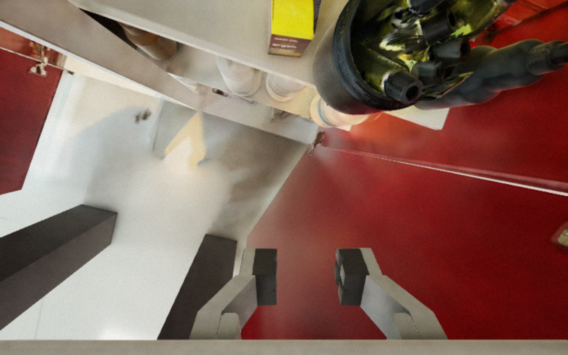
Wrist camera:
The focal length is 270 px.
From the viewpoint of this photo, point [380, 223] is 15 inches away.
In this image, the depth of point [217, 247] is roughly 42 inches.
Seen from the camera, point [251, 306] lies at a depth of 4 inches.
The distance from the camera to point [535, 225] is 8 inches.
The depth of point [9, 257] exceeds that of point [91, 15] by 8 inches.
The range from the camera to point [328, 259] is 17 inches.
